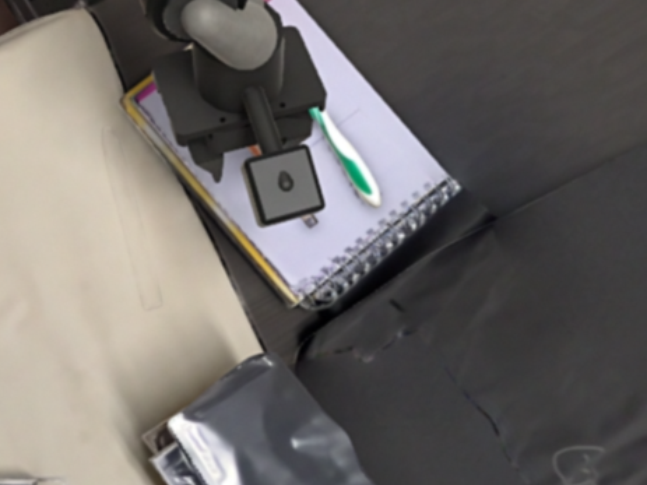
Does the spot at (329, 383) sit beyond the 1.7 m mark from the camera? No.
Estimate the depth separation of the dark grey bag located at (562, 376) relative to the silver zip bag located at (303, 484). ~0.162 m.
Depth estimate for the spot at (262, 340), please. ~0.796 m.
how far away is the dark grey bag located at (562, 376) from the silver zip bag located at (303, 484) ~0.271 m.
please estimate depth for the spot at (403, 440) ~0.775 m.
distance camera the spot at (637, 397) ~0.816 m.
